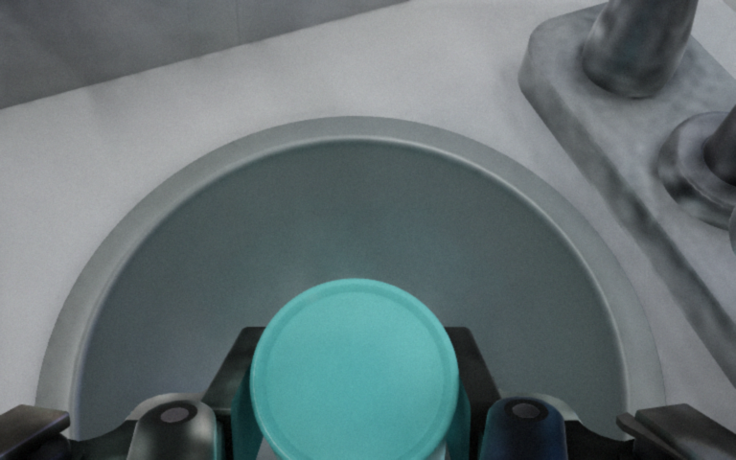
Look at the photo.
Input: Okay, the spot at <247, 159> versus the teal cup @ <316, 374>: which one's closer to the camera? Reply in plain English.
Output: The nearer one is the teal cup @ <316, 374>.
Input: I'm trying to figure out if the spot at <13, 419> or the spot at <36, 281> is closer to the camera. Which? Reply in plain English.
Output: I'd say the spot at <13, 419>.
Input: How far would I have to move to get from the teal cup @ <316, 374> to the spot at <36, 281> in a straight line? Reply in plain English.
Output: ~10.7 cm
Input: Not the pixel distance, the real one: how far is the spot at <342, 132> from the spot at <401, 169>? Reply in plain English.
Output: Close to 2.4 cm.
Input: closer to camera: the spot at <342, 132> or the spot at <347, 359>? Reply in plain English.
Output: The spot at <347, 359> sits closer.
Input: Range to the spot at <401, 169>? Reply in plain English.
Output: It's 20.1 cm away.
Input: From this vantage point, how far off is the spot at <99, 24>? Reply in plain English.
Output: About 19.2 cm from the camera.
